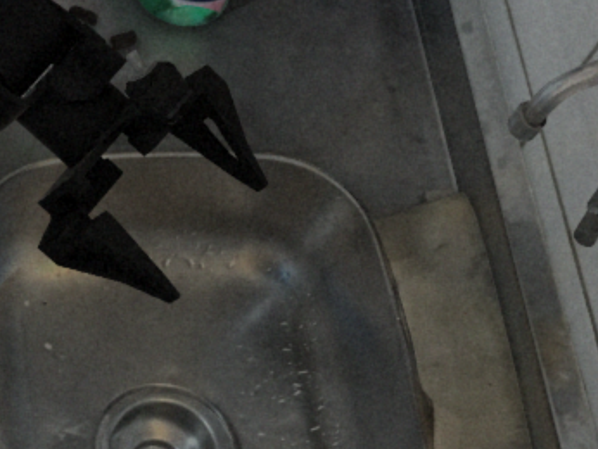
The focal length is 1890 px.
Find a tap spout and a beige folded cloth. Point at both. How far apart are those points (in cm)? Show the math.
Tap spout: pixel (526, 130), depth: about 125.4 cm
Beige folded cloth: pixel (467, 351), depth: about 160.5 cm
Offset across the image: about 17.8 cm
Depth offset = 160.5 - 125.4 = 35.1 cm
Distance = sqrt(offset across the image^2 + depth offset^2) = sqrt(17.8^2 + 35.1^2) = 39.4 cm
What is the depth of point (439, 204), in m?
1.668
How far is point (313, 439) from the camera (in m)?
1.668
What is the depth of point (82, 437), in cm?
160.1
